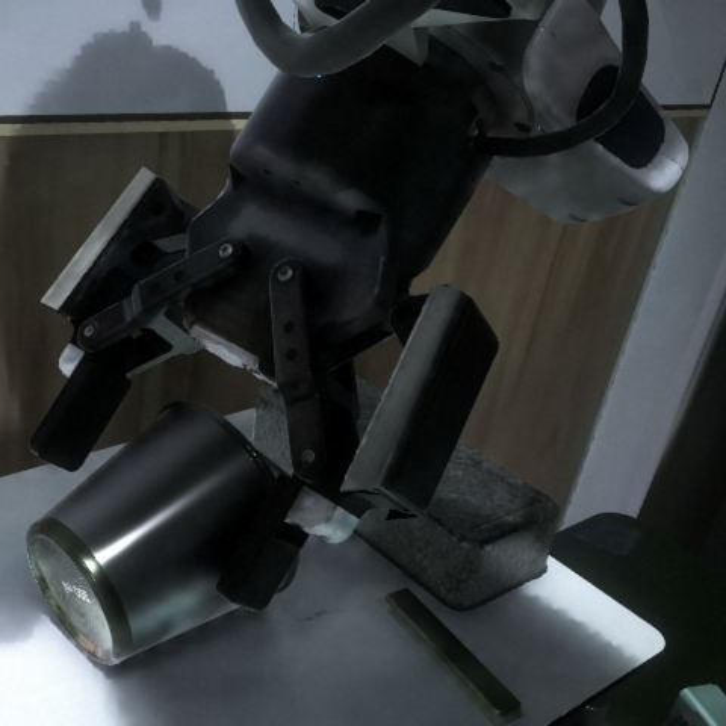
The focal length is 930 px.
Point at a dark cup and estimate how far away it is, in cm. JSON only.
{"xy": [129, 543], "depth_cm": 26.3}
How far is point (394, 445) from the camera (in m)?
0.24
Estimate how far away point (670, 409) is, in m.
1.03
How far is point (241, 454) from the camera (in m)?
0.28
